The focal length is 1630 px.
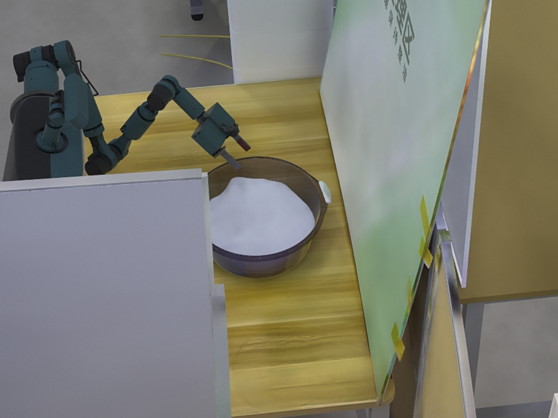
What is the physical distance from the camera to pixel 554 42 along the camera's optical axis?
16.605 feet

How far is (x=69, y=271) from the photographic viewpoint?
3160mm

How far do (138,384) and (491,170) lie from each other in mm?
1630

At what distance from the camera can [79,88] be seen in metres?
3.996

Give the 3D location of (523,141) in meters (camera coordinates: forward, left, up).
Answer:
(4.790, -0.720, 0.199)

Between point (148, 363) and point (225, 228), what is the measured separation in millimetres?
1115

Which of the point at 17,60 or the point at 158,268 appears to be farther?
the point at 17,60

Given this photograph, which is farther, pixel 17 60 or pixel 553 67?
pixel 553 67

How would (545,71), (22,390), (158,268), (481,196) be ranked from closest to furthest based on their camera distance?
1. (158,268)
2. (22,390)
3. (481,196)
4. (545,71)

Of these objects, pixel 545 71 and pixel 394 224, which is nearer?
pixel 394 224

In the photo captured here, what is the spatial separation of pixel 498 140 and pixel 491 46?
0.403 meters

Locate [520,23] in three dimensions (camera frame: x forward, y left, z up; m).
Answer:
(5.121, -0.760, 0.584)

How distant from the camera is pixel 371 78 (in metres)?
4.293

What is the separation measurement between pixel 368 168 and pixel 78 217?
1452 millimetres

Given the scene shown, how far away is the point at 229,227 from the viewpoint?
4.476 metres

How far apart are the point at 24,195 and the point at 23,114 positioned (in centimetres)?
116.8

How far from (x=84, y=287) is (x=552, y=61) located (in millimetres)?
2263

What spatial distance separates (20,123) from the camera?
13.463ft

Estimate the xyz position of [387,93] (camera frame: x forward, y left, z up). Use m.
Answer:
(4.122, -0.274, 0.292)

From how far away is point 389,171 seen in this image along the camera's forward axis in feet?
13.513

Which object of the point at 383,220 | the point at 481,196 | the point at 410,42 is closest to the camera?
the point at 410,42

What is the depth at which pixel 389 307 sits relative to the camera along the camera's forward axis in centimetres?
410.4

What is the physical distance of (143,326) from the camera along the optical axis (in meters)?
3.302
